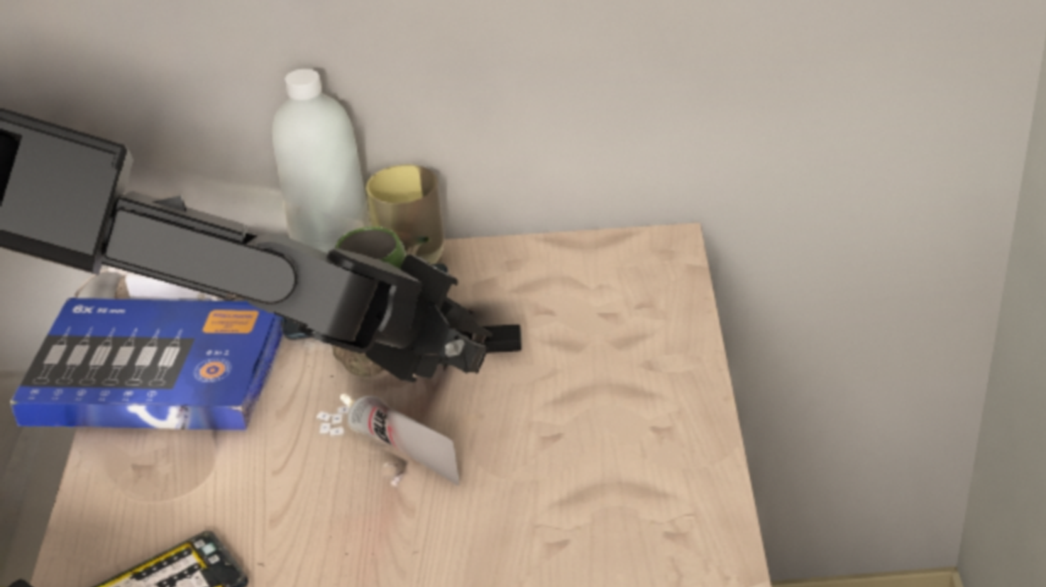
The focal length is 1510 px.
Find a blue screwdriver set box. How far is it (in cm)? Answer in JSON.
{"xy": [85, 371], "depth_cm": 138.7}
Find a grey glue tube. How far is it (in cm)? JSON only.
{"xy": [442, 462], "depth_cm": 129.4}
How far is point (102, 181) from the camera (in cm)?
118.9
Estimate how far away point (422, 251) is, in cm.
151.2
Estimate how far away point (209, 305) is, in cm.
145.7
